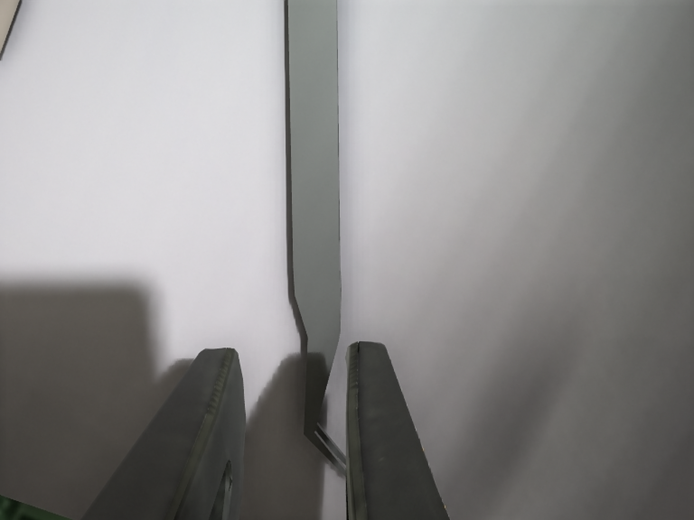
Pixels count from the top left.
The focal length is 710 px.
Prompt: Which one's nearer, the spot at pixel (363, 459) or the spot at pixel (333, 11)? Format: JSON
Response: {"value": "spot at pixel (363, 459)"}

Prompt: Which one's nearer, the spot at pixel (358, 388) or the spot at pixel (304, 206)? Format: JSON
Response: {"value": "spot at pixel (358, 388)"}

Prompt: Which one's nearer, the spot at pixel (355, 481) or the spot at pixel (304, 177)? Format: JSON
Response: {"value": "spot at pixel (355, 481)"}

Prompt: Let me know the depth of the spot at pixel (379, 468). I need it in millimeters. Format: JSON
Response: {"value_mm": 72}

